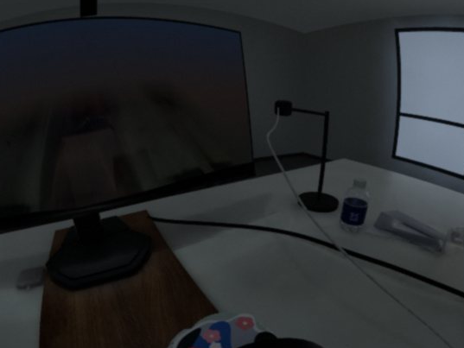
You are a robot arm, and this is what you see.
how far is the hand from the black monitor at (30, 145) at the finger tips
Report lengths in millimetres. Close to 352 millimetres.
